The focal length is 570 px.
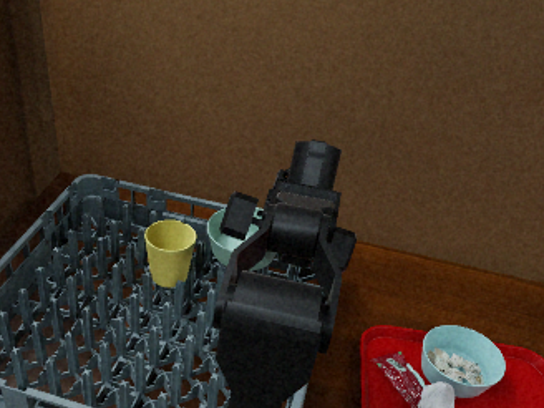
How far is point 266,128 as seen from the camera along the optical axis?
1099 mm

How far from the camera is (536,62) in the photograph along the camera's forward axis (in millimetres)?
963

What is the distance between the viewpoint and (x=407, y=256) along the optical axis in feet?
3.77

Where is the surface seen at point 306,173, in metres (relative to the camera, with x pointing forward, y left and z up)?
(0.693, -0.036, 0.031)

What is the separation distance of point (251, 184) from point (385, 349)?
423 millimetres

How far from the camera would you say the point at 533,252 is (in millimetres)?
1111

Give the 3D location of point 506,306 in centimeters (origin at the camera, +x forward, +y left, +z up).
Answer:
(106.4, -41.3, -19.0)

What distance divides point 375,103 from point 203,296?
1.434 feet

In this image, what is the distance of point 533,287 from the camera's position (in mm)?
1119

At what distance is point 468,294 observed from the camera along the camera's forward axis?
3.533ft

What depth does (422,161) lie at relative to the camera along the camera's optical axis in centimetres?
107.1

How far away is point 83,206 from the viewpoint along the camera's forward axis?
106.2 cm

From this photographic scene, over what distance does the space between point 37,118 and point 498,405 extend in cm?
95.4
